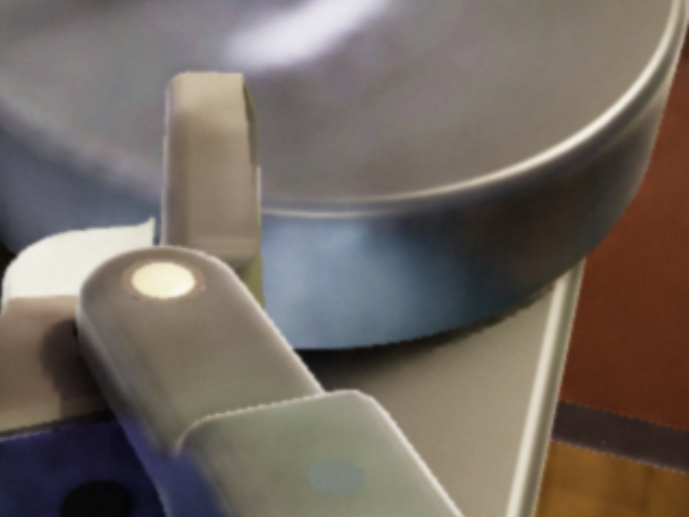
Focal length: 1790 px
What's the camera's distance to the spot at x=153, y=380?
11.3 centimeters
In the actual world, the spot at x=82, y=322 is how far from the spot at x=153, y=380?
1.1 centimeters
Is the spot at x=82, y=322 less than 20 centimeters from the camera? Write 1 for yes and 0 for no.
1
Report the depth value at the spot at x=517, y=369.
25.3 centimeters
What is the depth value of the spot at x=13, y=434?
11.8 centimeters
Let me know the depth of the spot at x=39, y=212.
24.4 centimeters
